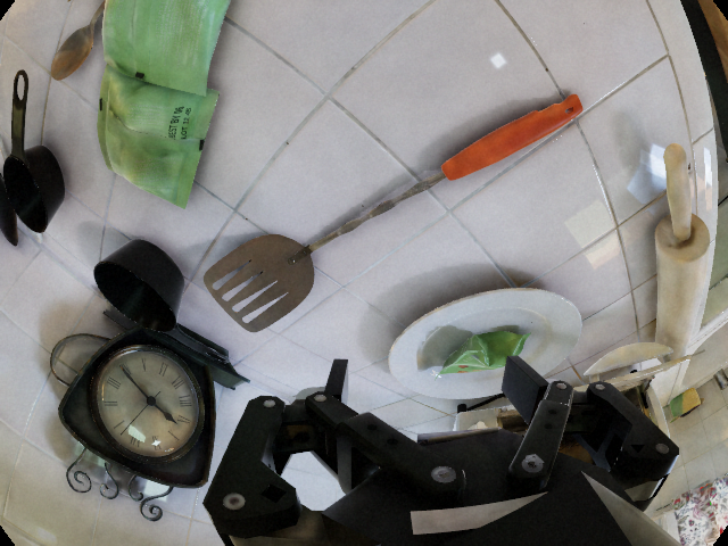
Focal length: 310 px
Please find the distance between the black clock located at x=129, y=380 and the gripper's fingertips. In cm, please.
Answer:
It's 30.5cm.
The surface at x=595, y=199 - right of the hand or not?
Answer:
Yes
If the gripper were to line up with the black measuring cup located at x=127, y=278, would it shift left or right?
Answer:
Going by the photo, left.
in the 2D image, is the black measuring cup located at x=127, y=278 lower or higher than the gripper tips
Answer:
The black measuring cup located at x=127, y=278 is higher in the 2D image.
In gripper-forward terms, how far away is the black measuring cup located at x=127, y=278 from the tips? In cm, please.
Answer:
Around 9.3cm forward.
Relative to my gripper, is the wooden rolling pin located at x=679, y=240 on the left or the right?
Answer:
It's right for the wooden rolling pin located at x=679, y=240.
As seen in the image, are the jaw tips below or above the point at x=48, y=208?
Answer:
In the image, the jaw tips are below the point at x=48, y=208.
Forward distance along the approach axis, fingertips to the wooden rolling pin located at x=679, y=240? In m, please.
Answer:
0.011m from the fingertips.
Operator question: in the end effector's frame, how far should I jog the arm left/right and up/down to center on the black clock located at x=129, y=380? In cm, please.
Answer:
Aligning the claw with the black clock located at x=129, y=380 in the gripper's frame takes 28.9cm left and 7.4cm down.
